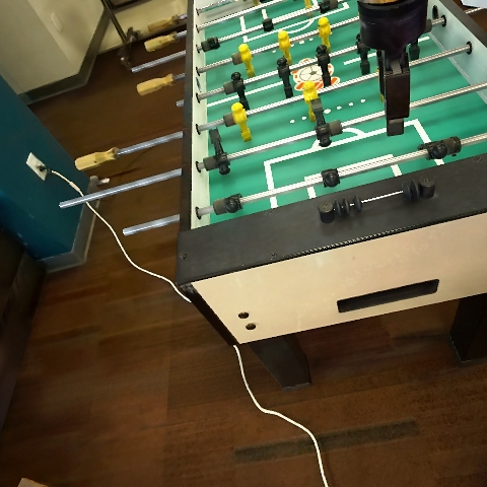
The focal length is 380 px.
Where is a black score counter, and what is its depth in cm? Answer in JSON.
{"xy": [427, 183], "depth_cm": 60.7}
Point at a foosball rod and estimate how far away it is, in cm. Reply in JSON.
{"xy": [230, 118], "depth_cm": 96.6}
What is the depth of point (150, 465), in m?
1.337
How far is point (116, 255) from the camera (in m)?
1.989
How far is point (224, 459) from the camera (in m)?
1.283
